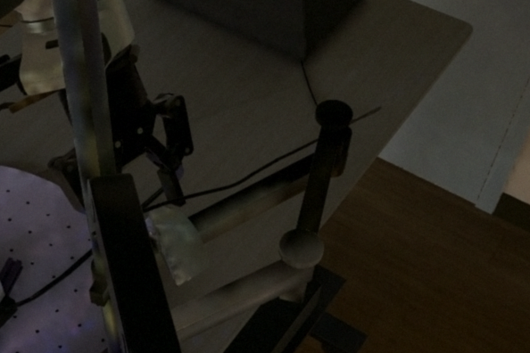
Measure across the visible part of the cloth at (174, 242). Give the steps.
Real size ≈ 3.9 cm
Endpoints: (159, 251), (197, 230)
Apparent size = sqrt((197 - 159)^2 + (251 - 230)^2) = 43 px
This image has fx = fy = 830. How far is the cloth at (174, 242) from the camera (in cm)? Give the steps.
Distance from the camera = focal length * real size / apparent size = 830 * 3.9 / 43 = 75.3 cm
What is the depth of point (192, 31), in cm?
148.4
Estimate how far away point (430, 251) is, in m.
2.505
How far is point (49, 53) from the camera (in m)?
0.646
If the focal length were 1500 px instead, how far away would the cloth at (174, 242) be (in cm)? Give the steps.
Distance from the camera = focal length * real size / apparent size = 1500 * 3.9 / 43 = 136.0 cm
